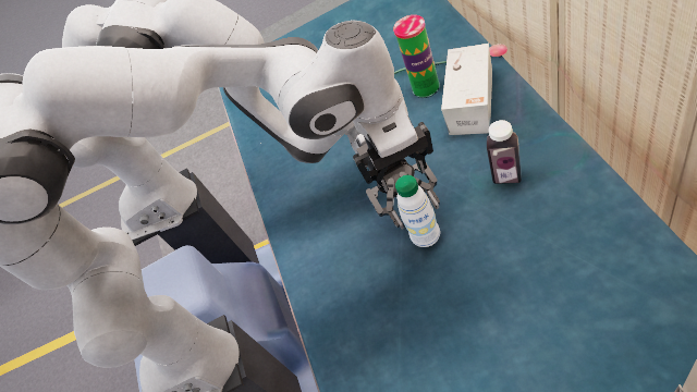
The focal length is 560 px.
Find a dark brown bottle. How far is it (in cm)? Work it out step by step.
Pixel: (502, 170)
Endpoints: (489, 160), (520, 156)
Apparent size = √((520 - 489)² + (160 - 156)²) = 31 px
Real size ≈ 6.2 cm
Depth = focal length · real size / apparent size = 560 · 6.2 / 31 = 112.0 cm
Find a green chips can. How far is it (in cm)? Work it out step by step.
Pixel: (413, 52)
Endpoints: (405, 68), (433, 60)
Apparent size = √((433 - 405)² + (68 - 60)²) = 29 px
Real size ≈ 7.0 cm
Depth = focal length · real size / apparent size = 560 · 7.0 / 29 = 135.2 cm
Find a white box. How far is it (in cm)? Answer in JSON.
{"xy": [475, 111], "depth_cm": 126.1}
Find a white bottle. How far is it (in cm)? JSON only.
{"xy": [419, 217], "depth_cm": 108.6}
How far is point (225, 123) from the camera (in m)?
2.827
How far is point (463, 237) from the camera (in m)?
1.165
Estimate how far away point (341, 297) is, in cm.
117.3
